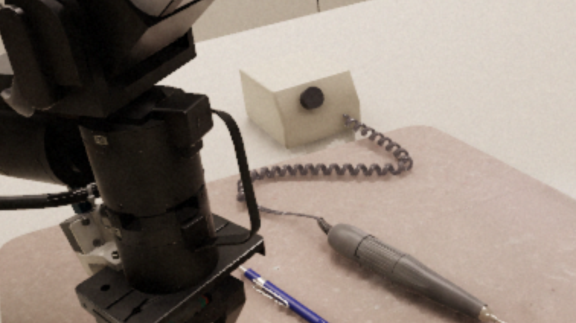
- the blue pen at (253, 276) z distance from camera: 491 millimeters
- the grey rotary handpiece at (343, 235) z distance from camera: 498 millimeters
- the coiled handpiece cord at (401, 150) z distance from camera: 645 millimeters
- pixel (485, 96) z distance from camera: 792 millimeters
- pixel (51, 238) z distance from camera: 594 millimeters
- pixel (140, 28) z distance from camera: 220 millimeters
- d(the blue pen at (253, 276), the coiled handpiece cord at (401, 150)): 251 millimeters
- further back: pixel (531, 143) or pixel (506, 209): pixel (531, 143)
